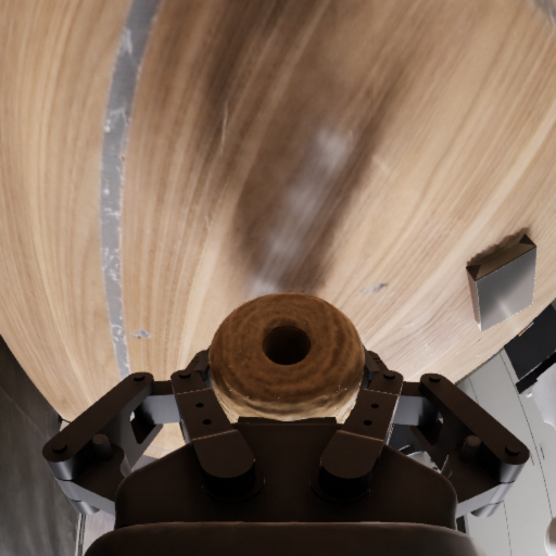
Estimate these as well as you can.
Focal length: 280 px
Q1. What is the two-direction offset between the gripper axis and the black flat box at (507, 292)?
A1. 20.1 cm to the right, then 2.3 cm up.

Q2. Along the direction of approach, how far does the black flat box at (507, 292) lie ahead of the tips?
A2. 5.8 cm.

